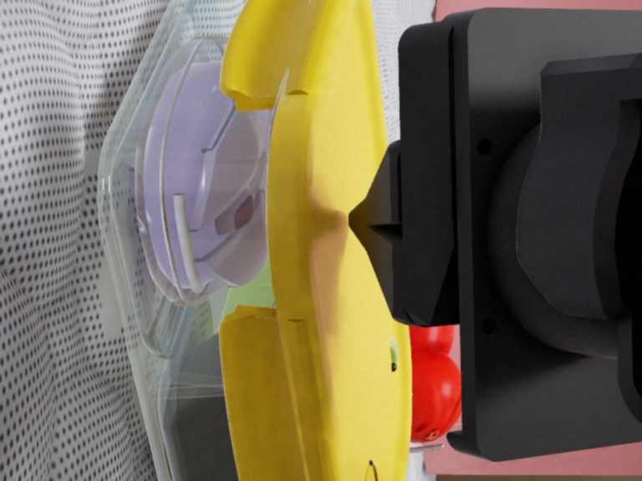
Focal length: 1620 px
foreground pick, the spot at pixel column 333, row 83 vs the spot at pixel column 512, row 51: The spot at pixel column 512, row 51.
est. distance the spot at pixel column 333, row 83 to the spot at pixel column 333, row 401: 8.8 cm.
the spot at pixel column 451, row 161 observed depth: 36.4 cm.
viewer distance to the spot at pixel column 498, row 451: 36.6 cm.
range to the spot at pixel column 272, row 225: 39.5 cm.
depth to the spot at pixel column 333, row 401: 42.9 cm.
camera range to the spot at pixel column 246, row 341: 41.4 cm.
